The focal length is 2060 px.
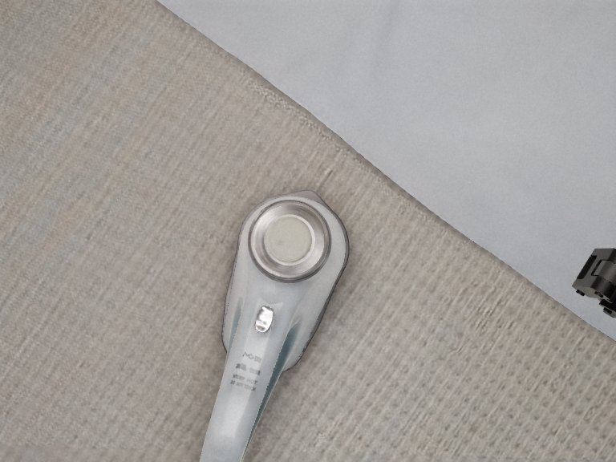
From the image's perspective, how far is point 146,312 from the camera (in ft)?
4.825

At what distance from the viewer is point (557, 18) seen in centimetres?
148.2

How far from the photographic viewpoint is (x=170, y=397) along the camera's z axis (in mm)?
1465

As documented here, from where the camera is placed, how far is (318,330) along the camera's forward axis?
4.820ft

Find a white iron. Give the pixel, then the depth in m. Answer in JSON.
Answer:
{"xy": [285, 293], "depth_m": 1.388}

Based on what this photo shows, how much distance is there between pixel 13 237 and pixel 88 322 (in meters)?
0.081

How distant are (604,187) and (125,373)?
36.6 centimetres

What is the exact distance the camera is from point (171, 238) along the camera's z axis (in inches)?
58.07

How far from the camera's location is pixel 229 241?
1475mm

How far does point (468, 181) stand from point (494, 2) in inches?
5.15

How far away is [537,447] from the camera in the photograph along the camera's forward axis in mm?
1459

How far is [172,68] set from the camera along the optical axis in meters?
1.485

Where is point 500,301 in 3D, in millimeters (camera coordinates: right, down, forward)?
(137, 50, 1468)

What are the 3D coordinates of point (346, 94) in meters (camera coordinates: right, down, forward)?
(0.028, -0.098, 1.479)

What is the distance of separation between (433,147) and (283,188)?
11.1 centimetres
